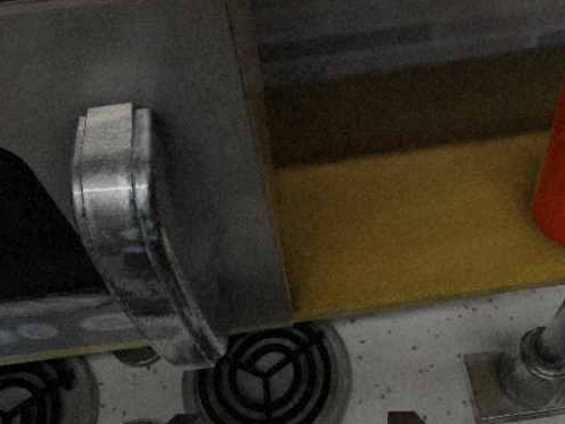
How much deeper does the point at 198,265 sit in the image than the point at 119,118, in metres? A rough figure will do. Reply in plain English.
Relative to the camera, the point at 198,265 is deeper than the point at 119,118 by 0.07 m.
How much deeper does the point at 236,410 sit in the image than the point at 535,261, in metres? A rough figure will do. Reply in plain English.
Relative to the camera, the point at 236,410 is deeper than the point at 535,261 by 0.21 m.
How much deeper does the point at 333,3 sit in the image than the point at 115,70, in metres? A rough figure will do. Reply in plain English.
Relative to the camera, the point at 333,3 is deeper than the point at 115,70 by 0.15 m.
